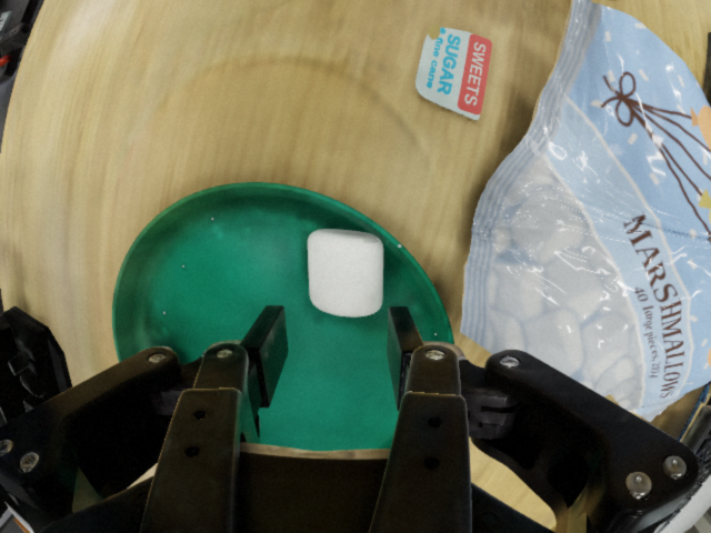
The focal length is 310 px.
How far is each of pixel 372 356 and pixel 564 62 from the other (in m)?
0.161

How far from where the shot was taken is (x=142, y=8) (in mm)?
114

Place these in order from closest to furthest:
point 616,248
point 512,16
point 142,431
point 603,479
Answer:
point 603,479 < point 142,431 < point 616,248 < point 512,16

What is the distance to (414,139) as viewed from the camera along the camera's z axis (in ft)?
0.435

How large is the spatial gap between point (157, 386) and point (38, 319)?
0.241 m

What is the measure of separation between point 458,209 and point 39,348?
31.0cm

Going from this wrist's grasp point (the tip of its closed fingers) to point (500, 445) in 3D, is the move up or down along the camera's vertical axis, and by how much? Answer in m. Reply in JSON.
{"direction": "down", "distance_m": 0.022}

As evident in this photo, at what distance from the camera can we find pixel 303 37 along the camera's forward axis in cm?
12.2

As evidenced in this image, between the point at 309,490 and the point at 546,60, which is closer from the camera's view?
the point at 309,490

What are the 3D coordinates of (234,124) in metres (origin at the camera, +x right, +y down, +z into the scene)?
(-0.058, -0.068, 0.133)

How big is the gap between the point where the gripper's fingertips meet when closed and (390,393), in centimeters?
6.3

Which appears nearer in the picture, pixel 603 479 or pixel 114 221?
pixel 603 479

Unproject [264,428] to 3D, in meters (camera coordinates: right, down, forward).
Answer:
(-0.055, 0.097, 0.167)

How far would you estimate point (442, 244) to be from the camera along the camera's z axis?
143 millimetres

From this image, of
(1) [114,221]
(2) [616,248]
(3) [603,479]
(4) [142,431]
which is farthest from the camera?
(1) [114,221]

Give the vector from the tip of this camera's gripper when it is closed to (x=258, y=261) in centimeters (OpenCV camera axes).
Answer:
(-3.9, -2.6, 2.2)

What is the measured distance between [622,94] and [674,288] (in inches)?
2.91

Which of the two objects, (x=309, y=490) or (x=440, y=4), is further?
(x=440, y=4)

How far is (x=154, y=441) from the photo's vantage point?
0.064 metres

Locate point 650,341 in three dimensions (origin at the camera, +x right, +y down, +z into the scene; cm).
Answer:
(12.6, 3.2, 9.0)

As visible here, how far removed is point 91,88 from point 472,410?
0.252m

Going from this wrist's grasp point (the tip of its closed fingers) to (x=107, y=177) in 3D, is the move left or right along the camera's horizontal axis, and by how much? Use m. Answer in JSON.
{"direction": "left", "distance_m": 0.138}

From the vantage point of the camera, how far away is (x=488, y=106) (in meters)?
0.127

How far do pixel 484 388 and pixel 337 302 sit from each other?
0.068m

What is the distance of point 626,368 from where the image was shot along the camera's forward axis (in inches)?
3.93

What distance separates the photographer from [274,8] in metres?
0.118

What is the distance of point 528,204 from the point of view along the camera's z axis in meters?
0.109
